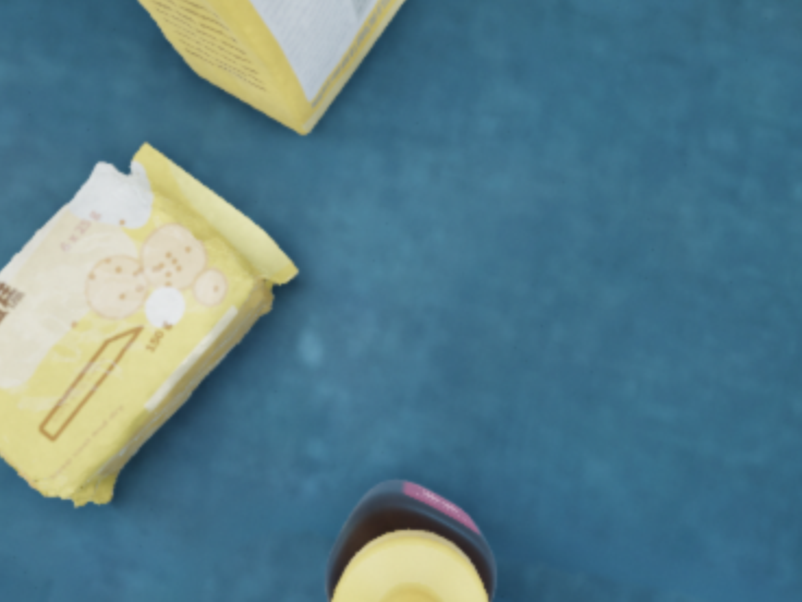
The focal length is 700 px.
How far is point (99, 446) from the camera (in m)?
0.281
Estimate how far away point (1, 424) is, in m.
0.279
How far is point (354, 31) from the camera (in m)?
0.334
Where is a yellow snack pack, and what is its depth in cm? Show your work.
Pixel: (53, 315)
Endpoints: (20, 251), (189, 395)
Span in pixels = sqrt((189 - 20)^2 + (395 - 251)^2) = 222 px
True span ≈ 9.1 cm
Depth = focal length * true span / span in pixels = 700 * 9.1 / 222 = 28.7 cm
